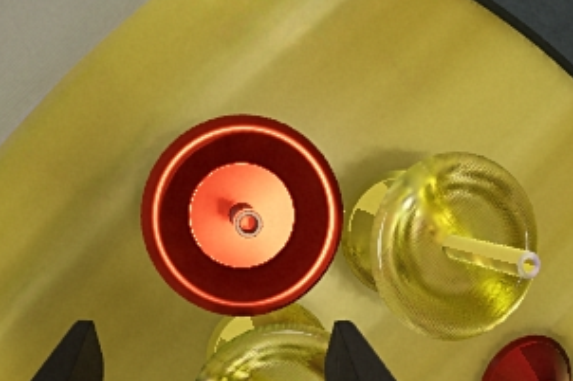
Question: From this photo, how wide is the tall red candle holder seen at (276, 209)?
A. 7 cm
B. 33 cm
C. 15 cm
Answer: A

